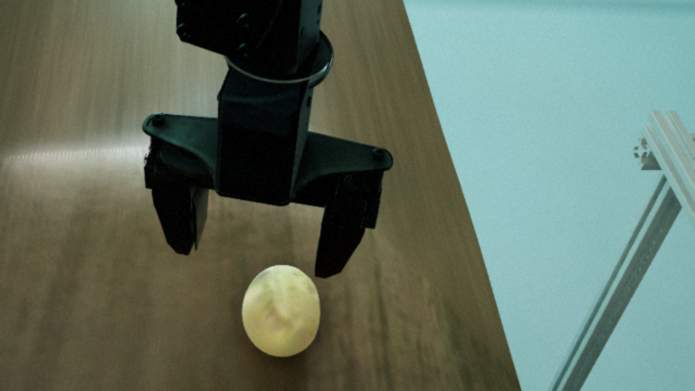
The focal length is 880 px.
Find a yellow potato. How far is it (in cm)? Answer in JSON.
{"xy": [292, 307], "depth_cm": 41.3}
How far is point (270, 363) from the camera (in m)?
0.426
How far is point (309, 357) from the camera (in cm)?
43.1
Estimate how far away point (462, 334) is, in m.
0.452
